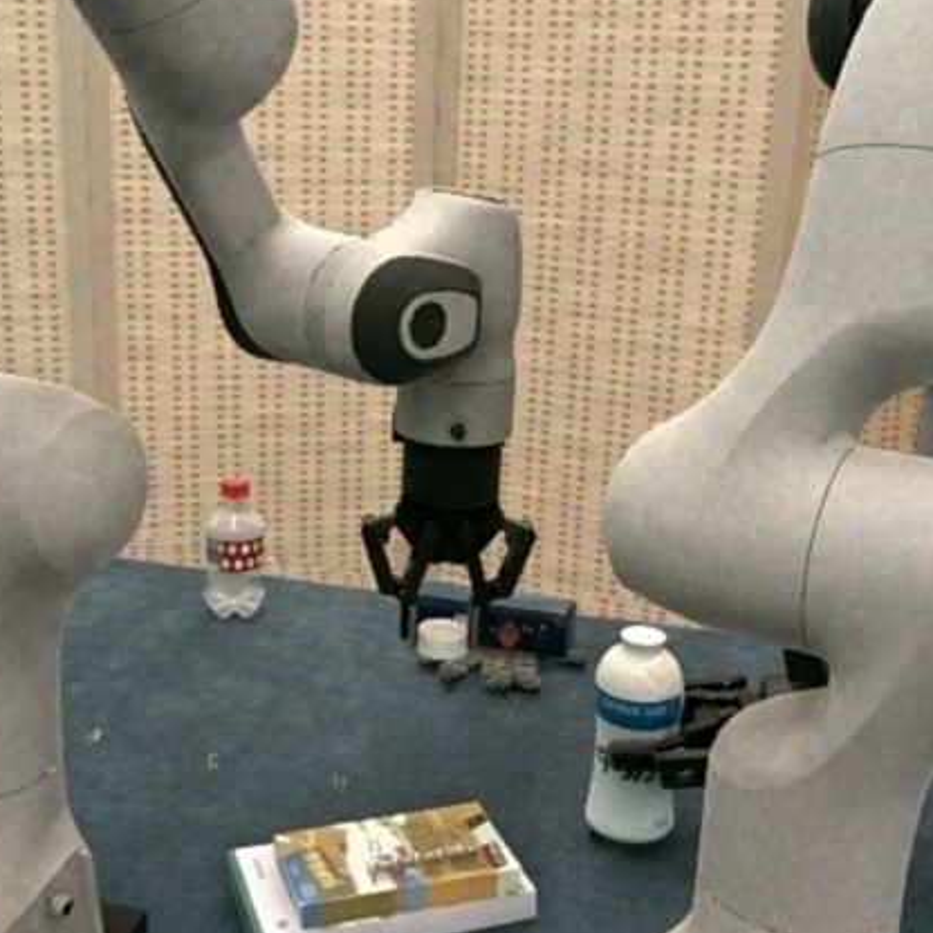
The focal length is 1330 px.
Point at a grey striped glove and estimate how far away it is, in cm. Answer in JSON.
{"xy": [510, 667], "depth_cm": 131.8}
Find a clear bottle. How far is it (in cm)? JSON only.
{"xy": [247, 537], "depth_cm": 139.2}
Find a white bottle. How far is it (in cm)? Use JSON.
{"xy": [635, 705], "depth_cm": 98.2}
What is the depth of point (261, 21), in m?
0.71
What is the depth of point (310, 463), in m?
2.02
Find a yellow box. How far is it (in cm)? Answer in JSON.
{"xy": [337, 891], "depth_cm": 89.0}
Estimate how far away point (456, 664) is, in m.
1.31
